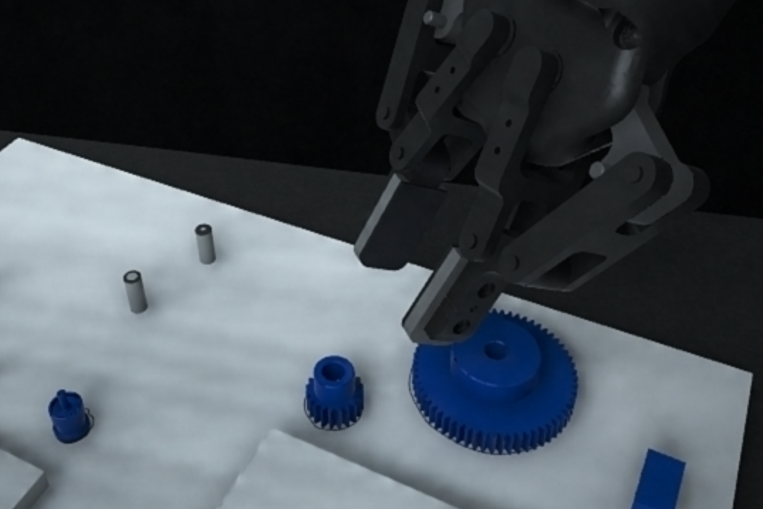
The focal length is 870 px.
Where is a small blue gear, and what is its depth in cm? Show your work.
Position in the image: (330, 394)
Edges: (334, 355), (334, 424)
Size in the image = 424 − 355 = 69 px
True size ≈ 2.6 cm
Distance from the camera = focal length × true size / size in the image = 870 × 2.6 / 69 = 32.8 cm
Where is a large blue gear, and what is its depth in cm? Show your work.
Position in the image: (525, 407)
Edges: (429, 419), (568, 354)
Size in the image = √((568 − 429)² + (419 − 354)²) = 153 px
True size ≈ 6.1 cm
Distance from the camera = focal length × true size / size in the image = 870 × 6.1 / 153 = 34.7 cm
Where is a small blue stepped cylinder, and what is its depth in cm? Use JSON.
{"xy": [61, 415], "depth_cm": 32.4}
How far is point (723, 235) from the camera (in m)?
0.41
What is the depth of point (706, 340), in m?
0.36
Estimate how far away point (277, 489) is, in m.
0.29
